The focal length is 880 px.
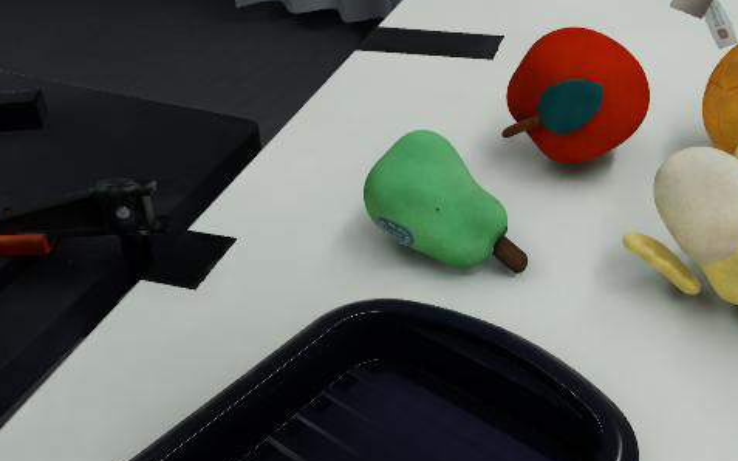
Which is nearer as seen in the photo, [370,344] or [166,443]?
[166,443]

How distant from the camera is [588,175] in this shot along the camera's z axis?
54.4cm

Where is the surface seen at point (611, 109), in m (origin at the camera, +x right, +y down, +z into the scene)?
(0.139, -0.070, 0.504)

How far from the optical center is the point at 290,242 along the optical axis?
1.643ft

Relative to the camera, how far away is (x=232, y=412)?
0.354 m

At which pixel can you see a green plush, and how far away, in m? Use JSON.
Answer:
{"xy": [438, 208], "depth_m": 0.455}

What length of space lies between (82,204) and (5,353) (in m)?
0.088

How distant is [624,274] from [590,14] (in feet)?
1.209

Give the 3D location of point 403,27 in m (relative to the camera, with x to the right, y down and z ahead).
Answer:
(0.029, -0.176, 0.758)

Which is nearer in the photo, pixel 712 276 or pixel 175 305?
pixel 712 276

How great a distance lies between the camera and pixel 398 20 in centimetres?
77.0

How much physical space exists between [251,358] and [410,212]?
11.0 centimetres

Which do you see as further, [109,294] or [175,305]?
[109,294]

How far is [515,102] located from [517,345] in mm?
208

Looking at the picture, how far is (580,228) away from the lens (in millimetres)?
498

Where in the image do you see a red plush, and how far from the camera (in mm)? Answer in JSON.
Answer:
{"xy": [585, 95], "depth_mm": 500}

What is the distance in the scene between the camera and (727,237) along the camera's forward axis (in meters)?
0.404

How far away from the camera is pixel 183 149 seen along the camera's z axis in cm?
60.2

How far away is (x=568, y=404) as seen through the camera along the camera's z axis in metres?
0.354
